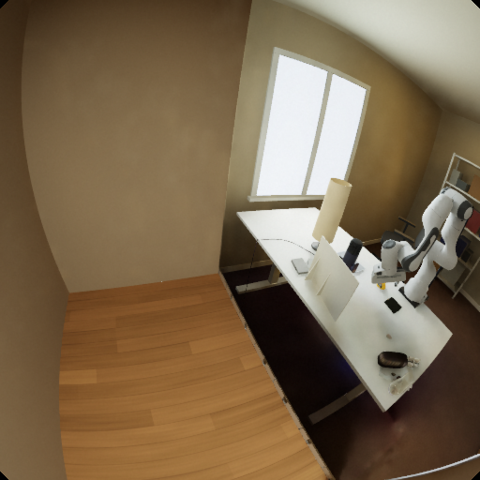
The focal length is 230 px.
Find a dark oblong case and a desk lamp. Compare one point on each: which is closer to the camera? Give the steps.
Dark oblong case: at (400, 363), depth ≈ 73.0 cm
Desk lamp: at (325, 225), depth ≈ 133.5 cm
Depths: 73.0 < 133.5
Closer: dark oblong case
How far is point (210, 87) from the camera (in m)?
1.28
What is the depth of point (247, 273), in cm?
231.6
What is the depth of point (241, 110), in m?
1.45
